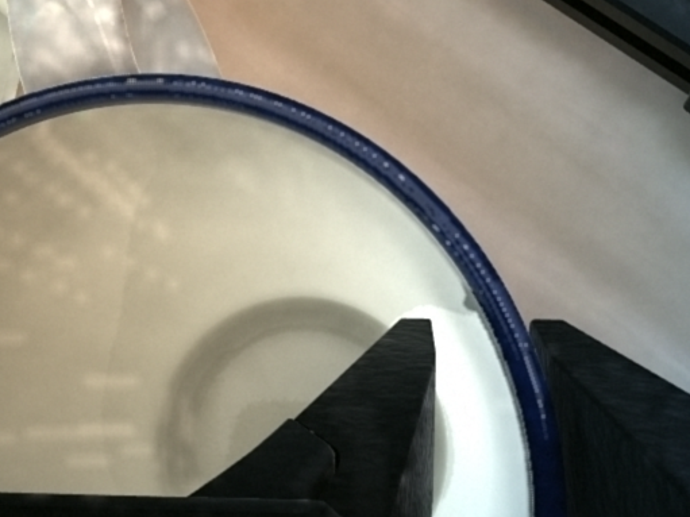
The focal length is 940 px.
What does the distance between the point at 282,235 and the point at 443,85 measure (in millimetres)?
83

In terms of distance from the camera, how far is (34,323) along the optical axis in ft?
0.449

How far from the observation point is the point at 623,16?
0.190m

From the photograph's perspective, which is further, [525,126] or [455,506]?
[525,126]

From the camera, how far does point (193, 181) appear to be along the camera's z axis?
12.1cm

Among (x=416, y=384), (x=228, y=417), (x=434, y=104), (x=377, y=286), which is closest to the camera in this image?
(x=416, y=384)

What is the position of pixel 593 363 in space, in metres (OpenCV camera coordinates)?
(0.024, 0.010, 0.091)

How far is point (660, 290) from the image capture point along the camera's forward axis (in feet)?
0.648

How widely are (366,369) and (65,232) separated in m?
0.055

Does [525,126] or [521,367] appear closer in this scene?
[521,367]

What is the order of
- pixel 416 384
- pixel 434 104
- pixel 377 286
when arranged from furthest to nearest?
pixel 434 104 → pixel 377 286 → pixel 416 384

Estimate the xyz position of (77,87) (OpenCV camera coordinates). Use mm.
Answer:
(-28, -18, 98)

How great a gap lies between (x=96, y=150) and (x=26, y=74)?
12mm

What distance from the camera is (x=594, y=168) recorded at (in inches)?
8.02

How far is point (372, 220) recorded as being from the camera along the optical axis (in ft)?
0.355

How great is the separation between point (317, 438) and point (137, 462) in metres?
0.114

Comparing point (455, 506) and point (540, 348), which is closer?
point (540, 348)

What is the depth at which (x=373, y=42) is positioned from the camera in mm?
216

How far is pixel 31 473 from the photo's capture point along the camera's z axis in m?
0.145

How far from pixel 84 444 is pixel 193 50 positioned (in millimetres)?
69

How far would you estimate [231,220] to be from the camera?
13.8cm

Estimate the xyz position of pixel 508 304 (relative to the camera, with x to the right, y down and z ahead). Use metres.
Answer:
(0.015, 0.004, 0.088)

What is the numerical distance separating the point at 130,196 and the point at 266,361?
7.5 cm
